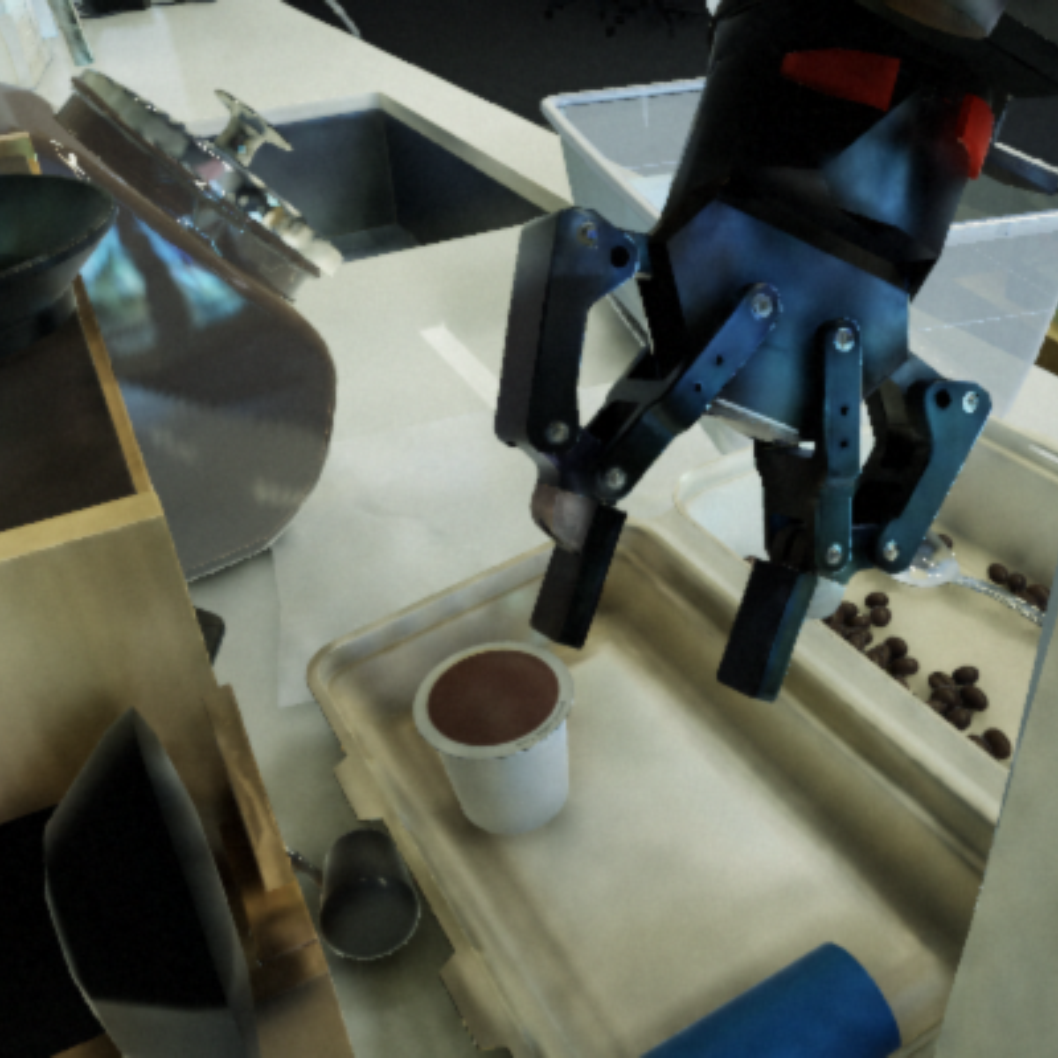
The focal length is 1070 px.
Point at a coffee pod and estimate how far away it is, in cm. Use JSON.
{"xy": [530, 696], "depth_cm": 32.5}
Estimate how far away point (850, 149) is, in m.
0.249
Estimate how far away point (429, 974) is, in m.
0.309
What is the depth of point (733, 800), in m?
0.341
